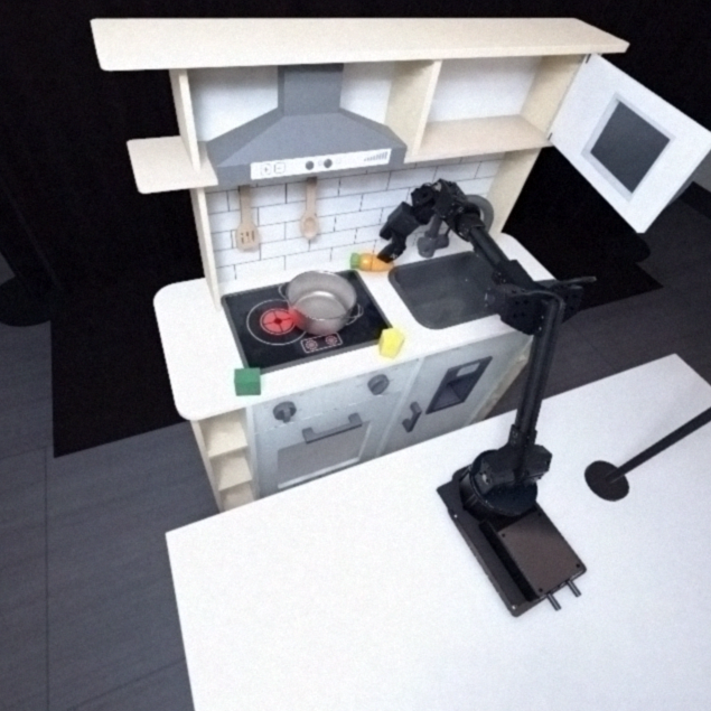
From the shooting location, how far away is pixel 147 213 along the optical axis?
1340 millimetres

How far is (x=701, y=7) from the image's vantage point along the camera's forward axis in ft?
4.770

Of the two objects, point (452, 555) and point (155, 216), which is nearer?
point (452, 555)

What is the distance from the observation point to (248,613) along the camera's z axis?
571 mm

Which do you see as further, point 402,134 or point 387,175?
point 387,175

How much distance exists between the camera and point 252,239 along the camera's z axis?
28.27 inches

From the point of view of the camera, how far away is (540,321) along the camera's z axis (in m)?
0.526

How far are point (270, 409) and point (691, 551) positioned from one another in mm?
723

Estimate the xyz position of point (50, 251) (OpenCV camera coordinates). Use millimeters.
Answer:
(-962, -328, 1278)

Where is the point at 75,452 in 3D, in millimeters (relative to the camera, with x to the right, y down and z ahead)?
(-754, 261, 1094)

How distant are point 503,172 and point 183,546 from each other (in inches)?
34.47

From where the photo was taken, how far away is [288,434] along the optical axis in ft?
2.645

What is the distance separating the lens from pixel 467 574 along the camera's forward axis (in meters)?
0.648

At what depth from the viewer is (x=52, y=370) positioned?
4.027ft

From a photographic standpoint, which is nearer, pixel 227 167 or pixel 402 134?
pixel 227 167

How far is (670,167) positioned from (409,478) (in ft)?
1.821

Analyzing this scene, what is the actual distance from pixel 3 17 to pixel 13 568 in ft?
3.995
